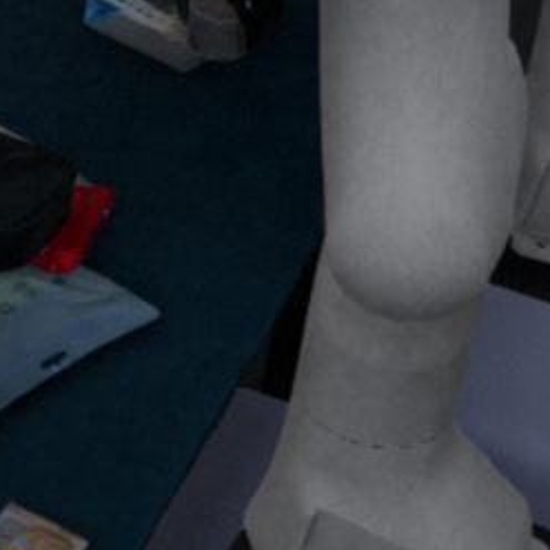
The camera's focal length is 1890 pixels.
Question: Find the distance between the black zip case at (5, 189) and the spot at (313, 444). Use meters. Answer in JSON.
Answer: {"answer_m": 0.43}

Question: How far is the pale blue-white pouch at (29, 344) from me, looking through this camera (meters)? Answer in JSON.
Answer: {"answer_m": 1.47}

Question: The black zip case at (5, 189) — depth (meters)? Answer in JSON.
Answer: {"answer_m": 1.55}

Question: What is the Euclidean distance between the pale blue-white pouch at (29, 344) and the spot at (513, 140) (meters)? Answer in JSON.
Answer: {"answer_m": 0.50}

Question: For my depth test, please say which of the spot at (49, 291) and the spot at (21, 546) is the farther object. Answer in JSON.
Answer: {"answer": "spot at (49, 291)"}

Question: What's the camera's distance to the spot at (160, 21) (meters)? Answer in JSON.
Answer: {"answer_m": 1.86}

